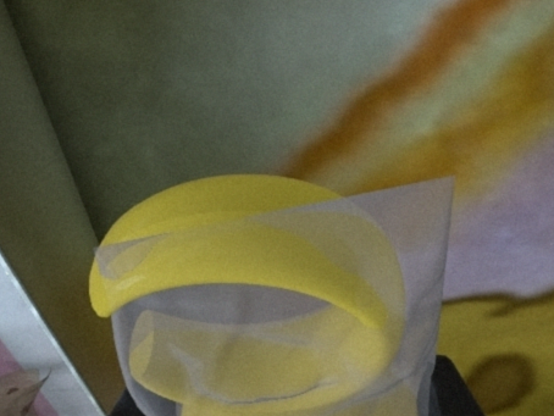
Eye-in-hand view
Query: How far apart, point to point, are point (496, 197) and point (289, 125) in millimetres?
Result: My estimate is 53 millimetres.
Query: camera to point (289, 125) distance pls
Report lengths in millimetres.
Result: The depth is 186 millimetres.
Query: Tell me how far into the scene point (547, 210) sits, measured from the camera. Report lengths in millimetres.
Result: Somewhere near 207 millimetres.
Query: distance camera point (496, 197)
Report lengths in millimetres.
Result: It's about 202 millimetres away.
